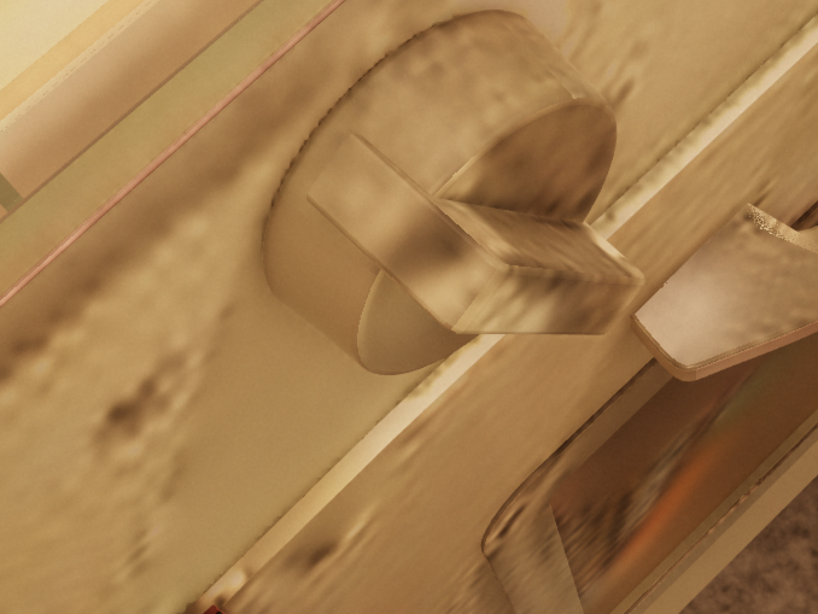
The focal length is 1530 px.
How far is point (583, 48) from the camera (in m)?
0.176
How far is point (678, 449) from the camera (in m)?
0.347
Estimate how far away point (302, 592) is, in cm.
22.4
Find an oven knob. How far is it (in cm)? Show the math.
Pixel: (465, 187)
Edge pixels: (409, 41), (468, 342)
Apparent size = sqrt((468 - 409)**2 + (342 - 41)**2) = 307 px
Physical size ~ 2.9 cm
Distance from the camera = focal length * physical size / apparent size = 1530 * 2.9 / 307 = 14.5 cm
